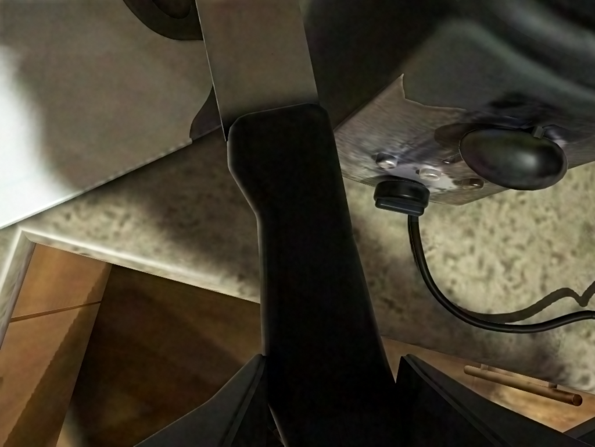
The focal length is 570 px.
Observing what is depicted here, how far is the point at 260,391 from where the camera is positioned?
0.346 feet

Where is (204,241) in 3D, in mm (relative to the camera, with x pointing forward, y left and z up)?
(313, 51, -10)

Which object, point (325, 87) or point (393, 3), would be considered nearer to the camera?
point (393, 3)

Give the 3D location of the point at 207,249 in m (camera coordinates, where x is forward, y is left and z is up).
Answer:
(0.313, 0.050, -0.014)

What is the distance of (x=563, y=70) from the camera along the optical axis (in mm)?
157

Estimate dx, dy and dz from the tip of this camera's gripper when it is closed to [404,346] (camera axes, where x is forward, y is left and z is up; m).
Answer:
(1.158, -0.234, -0.244)

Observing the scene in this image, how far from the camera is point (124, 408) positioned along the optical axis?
45.09 inches

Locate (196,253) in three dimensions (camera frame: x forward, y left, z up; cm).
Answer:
(31.1, 5.5, -1.6)

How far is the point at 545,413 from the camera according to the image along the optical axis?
4.417 ft

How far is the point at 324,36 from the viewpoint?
8.79 inches

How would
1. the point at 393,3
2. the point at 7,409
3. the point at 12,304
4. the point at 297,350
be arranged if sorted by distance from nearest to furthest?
the point at 297,350 < the point at 393,3 < the point at 12,304 < the point at 7,409

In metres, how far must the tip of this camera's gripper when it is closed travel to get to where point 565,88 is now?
0.105

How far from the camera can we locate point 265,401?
121 millimetres

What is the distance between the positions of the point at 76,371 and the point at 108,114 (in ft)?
2.674

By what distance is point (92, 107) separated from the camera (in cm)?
29.9

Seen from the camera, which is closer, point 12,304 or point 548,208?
point 12,304

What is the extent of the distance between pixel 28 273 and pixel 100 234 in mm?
212

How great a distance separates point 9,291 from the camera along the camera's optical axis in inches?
11.56

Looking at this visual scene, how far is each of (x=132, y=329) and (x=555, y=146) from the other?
3.571ft

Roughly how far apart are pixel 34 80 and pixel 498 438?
29.2 cm

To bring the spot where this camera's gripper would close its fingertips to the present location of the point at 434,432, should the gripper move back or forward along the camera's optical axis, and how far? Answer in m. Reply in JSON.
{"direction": "back", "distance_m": 0.032}

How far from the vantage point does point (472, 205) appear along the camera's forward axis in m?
0.351

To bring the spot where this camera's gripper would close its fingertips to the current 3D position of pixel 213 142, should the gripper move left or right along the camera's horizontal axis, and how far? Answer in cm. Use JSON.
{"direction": "left", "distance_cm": 5.4}

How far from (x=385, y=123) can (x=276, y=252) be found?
12.2 centimetres

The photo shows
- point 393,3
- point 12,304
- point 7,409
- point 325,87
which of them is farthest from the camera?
point 7,409

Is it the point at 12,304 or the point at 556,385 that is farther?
the point at 556,385

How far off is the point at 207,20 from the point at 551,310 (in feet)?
1.004
